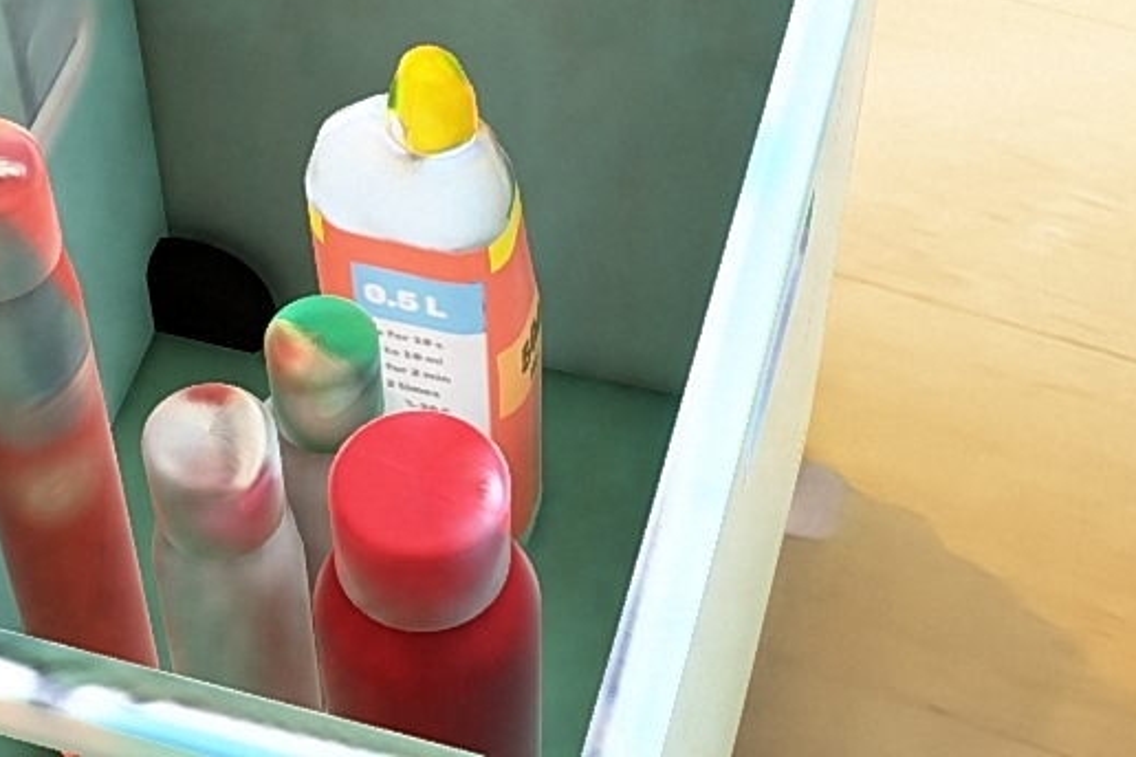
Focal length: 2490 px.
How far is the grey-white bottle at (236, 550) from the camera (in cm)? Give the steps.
Physical size: about 5.1 cm
Edge pixels: (152, 561), (303, 543)
Apparent size = sqrt((303 - 152)^2 + (561 - 543)^2) = 152 px
Distance from the camera = focal length * physical size / apparent size = 2490 * 5.1 / 152 = 83.5 cm
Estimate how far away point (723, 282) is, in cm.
65.9
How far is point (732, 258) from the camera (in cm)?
66.4
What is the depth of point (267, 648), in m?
0.852
